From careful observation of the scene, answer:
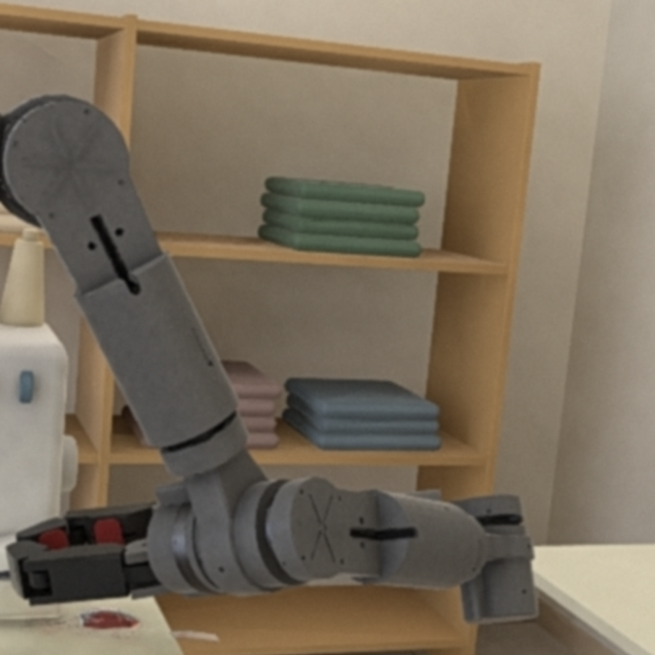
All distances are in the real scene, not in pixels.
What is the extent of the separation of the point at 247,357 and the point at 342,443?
0.414m

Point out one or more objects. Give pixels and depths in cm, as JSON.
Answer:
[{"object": "white sewing machine", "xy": [18, 446], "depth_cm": 126.8}]

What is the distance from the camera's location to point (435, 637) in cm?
299.3

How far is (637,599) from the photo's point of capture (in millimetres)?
1492

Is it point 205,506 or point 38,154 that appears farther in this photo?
point 205,506

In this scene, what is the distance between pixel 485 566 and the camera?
3.571ft

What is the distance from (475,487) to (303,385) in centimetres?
47.8

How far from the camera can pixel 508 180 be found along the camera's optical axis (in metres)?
2.907

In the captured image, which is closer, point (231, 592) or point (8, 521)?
point (231, 592)

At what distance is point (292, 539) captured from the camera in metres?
0.877

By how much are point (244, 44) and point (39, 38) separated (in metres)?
0.522

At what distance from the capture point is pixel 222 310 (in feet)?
10.168

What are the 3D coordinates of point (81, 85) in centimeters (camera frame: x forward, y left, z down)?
(290.6, 56.8, -56.0)

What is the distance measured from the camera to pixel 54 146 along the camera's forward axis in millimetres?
850

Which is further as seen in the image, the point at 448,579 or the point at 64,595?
the point at 64,595

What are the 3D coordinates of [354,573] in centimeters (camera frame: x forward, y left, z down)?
(92.9, -2.0, 18.2)

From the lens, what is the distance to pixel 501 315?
291.0 cm

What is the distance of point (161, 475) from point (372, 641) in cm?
66.0
